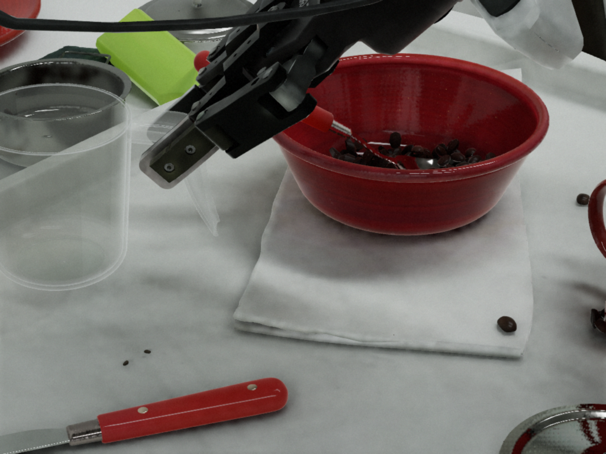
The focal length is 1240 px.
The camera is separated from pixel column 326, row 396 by 57.4 cm.
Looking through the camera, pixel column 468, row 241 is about 68.9 cm away.
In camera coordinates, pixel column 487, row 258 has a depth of 67.4 cm.
